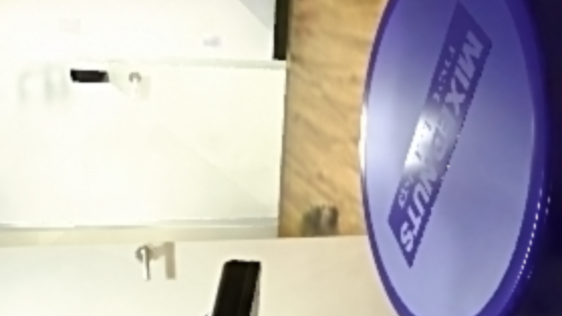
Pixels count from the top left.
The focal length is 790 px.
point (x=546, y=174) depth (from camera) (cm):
16.1
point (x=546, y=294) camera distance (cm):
17.2
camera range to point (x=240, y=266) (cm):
14.9
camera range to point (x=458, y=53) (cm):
19.9
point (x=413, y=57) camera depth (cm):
22.5
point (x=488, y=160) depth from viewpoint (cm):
18.4
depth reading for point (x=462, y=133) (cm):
19.6
